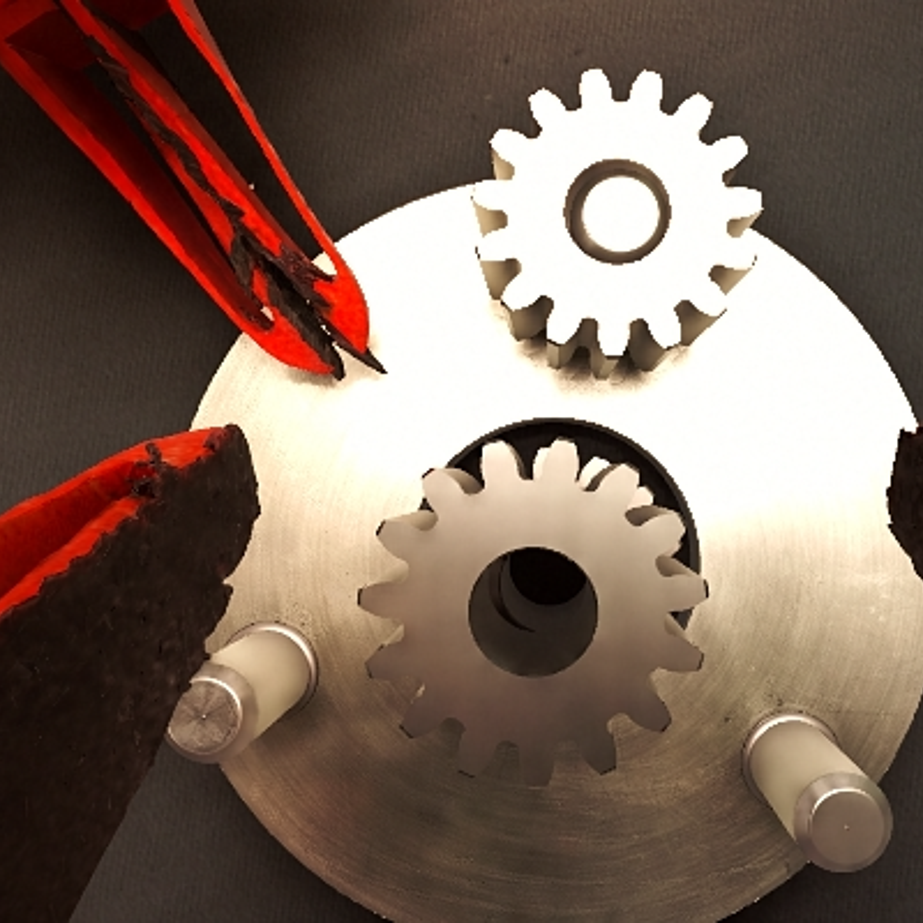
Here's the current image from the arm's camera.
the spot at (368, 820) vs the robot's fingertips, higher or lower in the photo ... Lower
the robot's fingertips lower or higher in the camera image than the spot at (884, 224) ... Lower
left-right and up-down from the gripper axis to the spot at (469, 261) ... Left 1.6 cm; up 1.0 cm
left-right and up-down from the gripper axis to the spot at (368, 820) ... Left 3.4 cm; down 7.5 cm
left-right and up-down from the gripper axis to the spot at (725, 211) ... Right 2.3 cm; up 2.3 cm
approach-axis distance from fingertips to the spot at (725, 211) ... 4.4 cm
